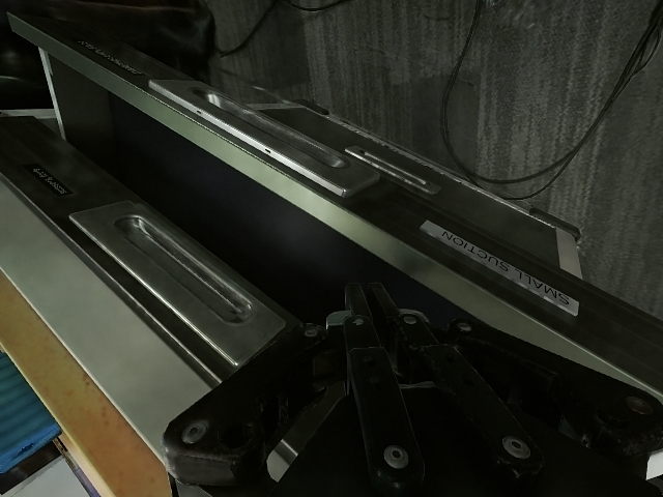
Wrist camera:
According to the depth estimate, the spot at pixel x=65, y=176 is 290 mm from the camera.
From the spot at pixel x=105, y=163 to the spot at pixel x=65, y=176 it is 173 mm.
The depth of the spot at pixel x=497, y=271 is 162 mm.
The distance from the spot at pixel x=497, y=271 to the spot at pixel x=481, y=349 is 73 mm.
